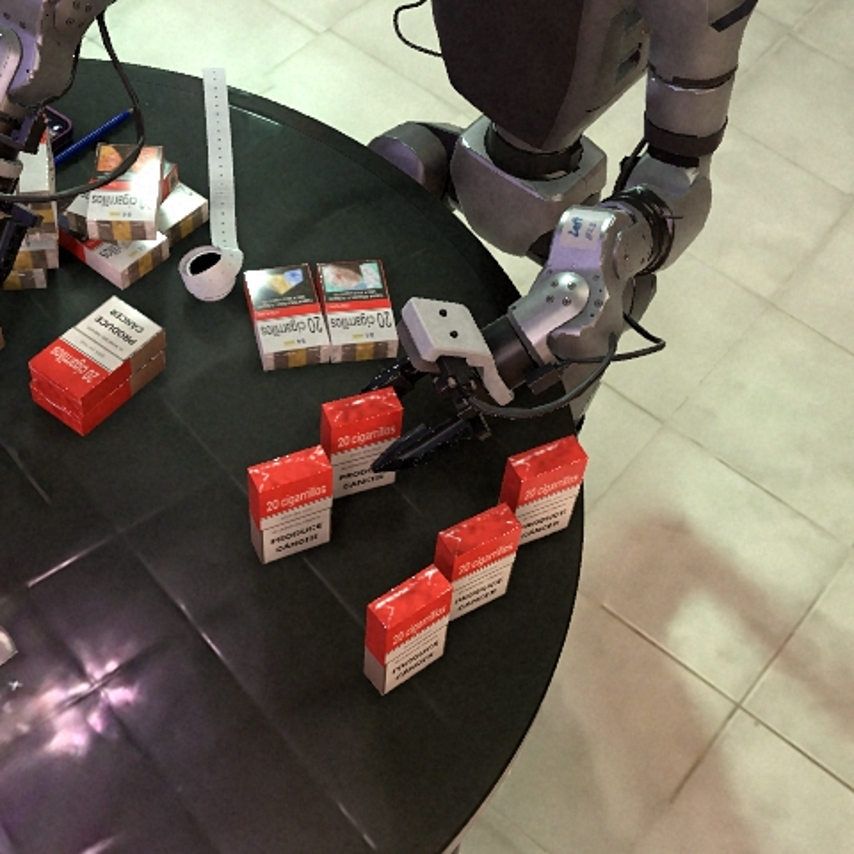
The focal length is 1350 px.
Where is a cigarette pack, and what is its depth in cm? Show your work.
Position in the image: (280, 500)
Edge pixels: (251, 517), (332, 491)
Span in pixels = sqrt((332 - 251)**2 + (517 - 491)**2) = 85 px
Real span ~ 6.2 cm
Distance = focal length * real span / span in pixels = 1350 * 6.2 / 85 = 98.5 cm
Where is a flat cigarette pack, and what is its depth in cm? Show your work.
Position in the image: (294, 296)
Edge pixels: (252, 324), (320, 308)
Span in pixels = sqrt((320 - 252)**2 + (324 - 308)**2) = 70 px
Real span ~ 5.7 cm
Distance = focal length * real span / span in pixels = 1350 * 5.7 / 70 = 109.9 cm
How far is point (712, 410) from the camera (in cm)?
207.4
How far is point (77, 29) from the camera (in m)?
0.97
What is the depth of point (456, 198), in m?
1.34
